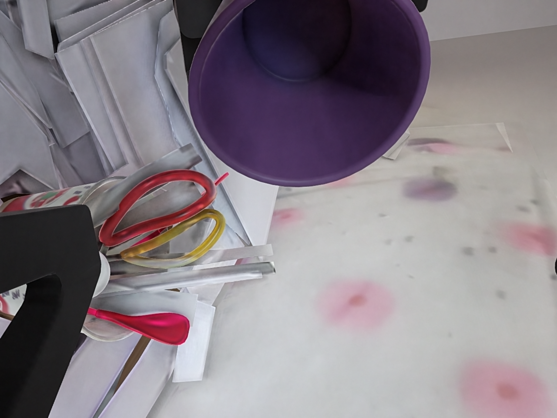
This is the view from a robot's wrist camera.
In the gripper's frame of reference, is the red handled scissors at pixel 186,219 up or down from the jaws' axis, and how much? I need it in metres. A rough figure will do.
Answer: Down: 0.12m
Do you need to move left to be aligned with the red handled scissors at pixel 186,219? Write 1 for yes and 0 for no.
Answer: 1
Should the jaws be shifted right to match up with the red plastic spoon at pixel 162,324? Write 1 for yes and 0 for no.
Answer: 0
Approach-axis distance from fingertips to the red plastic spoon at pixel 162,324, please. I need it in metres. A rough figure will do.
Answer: 0.19m
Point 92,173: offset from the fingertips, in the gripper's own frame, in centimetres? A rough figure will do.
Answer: Left: 19cm; down: 11cm; forward: 31cm
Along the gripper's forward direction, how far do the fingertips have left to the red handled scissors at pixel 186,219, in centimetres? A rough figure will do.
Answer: 25cm
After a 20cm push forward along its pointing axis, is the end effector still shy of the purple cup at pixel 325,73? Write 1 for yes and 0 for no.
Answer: 0
